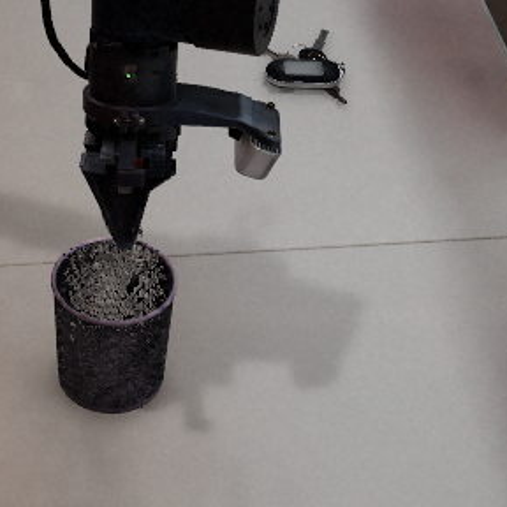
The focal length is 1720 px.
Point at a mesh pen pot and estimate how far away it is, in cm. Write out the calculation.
Location: (106, 382)
Opposite edges: (54, 325), (170, 325)
Size in pixels = 170 - 54 = 116 px
Physical size ≈ 8.3 cm
Distance from the camera = focal length × physical size / size in pixels = 1720 × 8.3 / 116 = 123.1 cm
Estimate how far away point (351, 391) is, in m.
1.286
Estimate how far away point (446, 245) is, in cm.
141.0
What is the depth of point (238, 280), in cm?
136.9
